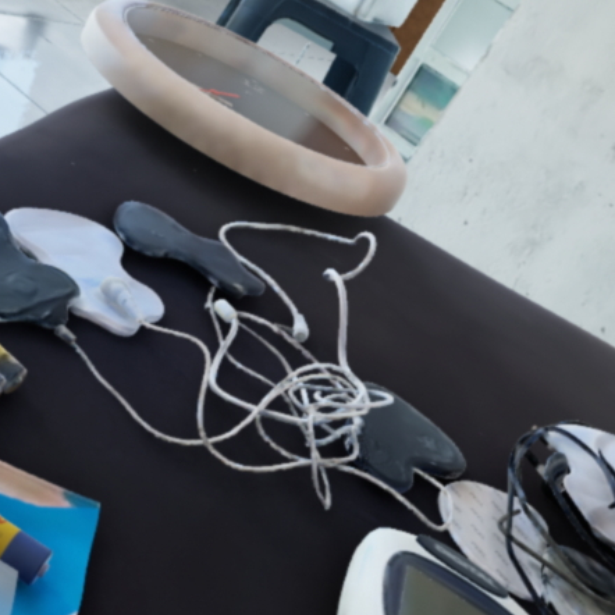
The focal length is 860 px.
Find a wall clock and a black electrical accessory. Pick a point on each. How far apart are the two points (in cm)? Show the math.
Wall clock: at (173, 60), depth ≈ 53.9 cm
Black electrical accessory: at (557, 462), depth ≈ 36.3 cm
Offset in the image plane ≈ 27.3 cm
Depth offset = 53.9 - 36.3 = 17.6 cm
Total distance = sqrt(offset in the image plane^2 + depth offset^2) = sqrt(27.3^2 + 17.6^2) = 32.5 cm
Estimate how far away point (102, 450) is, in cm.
28.1
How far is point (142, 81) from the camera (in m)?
0.50
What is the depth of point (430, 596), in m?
0.25
